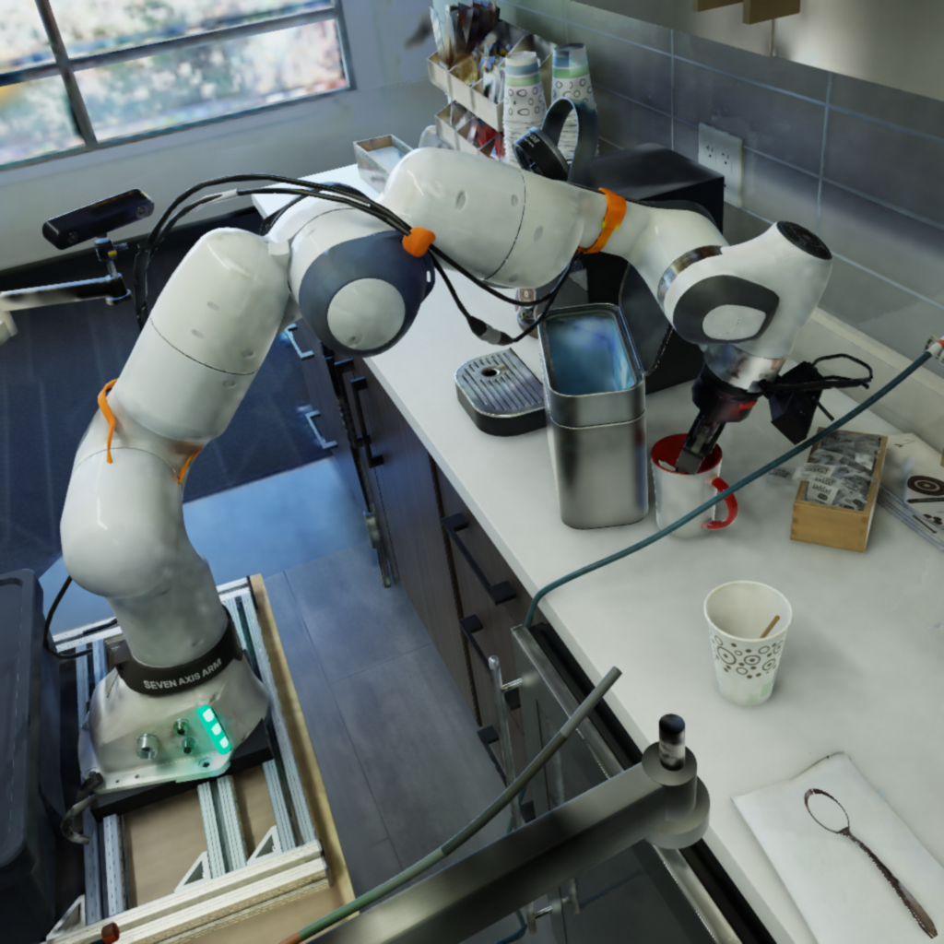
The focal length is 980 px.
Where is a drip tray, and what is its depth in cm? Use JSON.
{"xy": [503, 384], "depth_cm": 158.1}
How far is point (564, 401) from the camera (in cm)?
121.3
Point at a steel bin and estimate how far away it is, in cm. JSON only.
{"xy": [586, 426], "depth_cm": 123.0}
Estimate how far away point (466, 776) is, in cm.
206.7
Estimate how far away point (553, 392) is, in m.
1.22
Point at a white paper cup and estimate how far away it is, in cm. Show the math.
Pixel: (737, 653)
Edge pixels: (742, 580), (766, 699)
Apparent size = sqrt((766 - 742)^2 + (699 - 580)^2) = 121 px
Actual size: about 13.2 cm
Depth = focal length * actual size / apparent size = 980 * 13.2 / 121 = 106.9 cm
